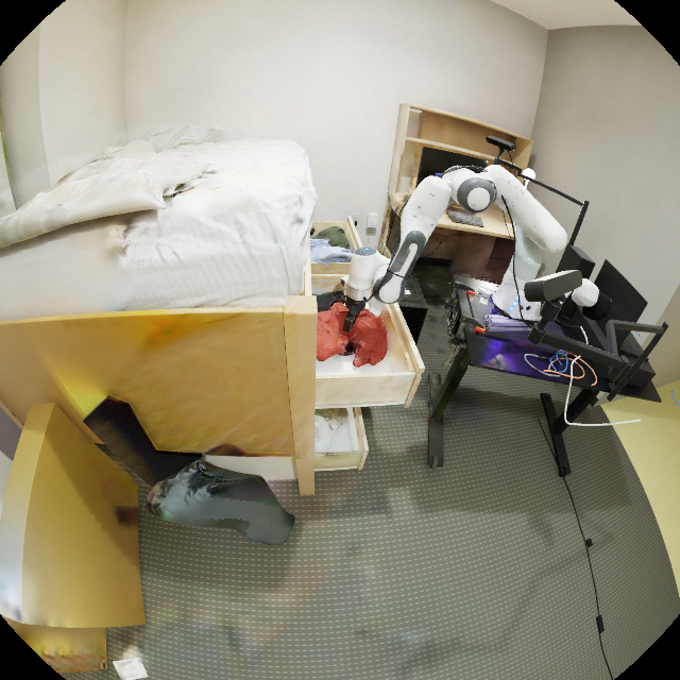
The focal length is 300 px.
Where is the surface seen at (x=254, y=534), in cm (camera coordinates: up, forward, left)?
(-76.6, 97.8, 33.6)

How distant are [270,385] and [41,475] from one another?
0.79m

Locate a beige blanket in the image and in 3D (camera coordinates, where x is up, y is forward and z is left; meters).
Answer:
(139, 181), at (0.351, 0.497, 0.442)

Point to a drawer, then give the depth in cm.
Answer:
(339,445), 138.0 cm

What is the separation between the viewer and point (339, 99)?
1.86 metres

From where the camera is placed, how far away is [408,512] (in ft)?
3.93

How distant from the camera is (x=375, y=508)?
121.0cm

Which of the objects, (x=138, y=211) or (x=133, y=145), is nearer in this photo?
(x=138, y=211)

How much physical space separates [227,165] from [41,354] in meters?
0.91

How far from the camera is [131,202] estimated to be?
488 mm

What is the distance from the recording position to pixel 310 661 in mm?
669

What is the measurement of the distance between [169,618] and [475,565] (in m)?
1.34

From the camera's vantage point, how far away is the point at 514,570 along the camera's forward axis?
3.092 ft

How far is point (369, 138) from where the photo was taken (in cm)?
211.3

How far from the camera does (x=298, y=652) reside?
0.69m

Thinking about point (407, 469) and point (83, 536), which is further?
point (407, 469)

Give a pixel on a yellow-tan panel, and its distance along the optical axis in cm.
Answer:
(82, 515), 62.9 cm

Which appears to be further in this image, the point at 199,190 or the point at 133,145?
the point at 133,145

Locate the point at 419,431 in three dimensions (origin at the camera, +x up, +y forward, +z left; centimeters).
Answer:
(-49.6, 153.5, -42.7)

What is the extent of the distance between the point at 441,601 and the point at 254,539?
82.8cm

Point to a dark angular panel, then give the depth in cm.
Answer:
(118, 432), 77.6 cm
